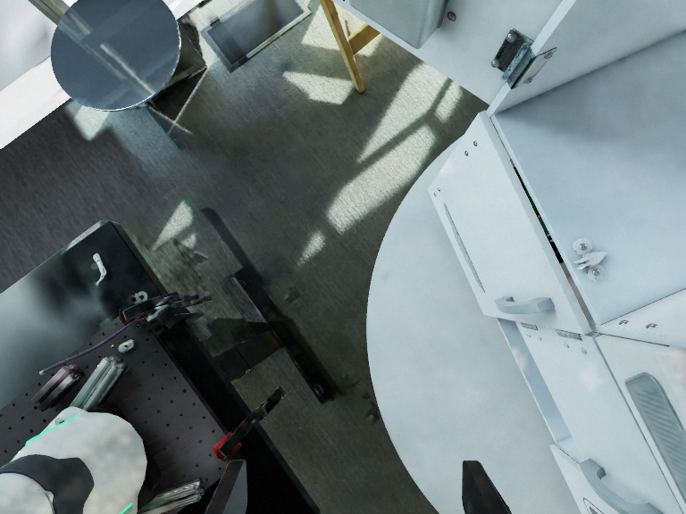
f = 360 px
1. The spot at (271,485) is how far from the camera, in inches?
Approximately 21.8 in.
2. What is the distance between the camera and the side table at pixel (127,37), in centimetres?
122.4 cm.
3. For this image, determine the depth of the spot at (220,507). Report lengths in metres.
It's 0.117 m away.
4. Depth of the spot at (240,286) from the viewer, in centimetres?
Maybe 139.8 cm.
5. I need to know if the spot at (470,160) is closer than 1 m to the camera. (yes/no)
Yes
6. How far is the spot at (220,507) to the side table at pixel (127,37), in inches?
Best guess: 61.1 in.
